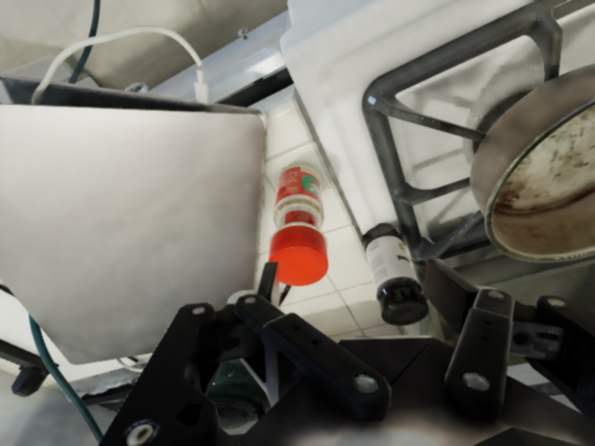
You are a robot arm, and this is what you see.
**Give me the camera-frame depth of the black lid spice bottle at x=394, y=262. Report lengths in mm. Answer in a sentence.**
The depth at the black lid spice bottle at x=394, y=262 is 297 mm.

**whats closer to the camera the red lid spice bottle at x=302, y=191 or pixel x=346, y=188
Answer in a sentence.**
From the camera's viewpoint, the closer of the red lid spice bottle at x=302, y=191 and pixel x=346, y=188 is the red lid spice bottle at x=302, y=191.

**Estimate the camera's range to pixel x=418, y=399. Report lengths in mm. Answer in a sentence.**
The z-distance from the camera to pixel x=418, y=399 is 72 mm.

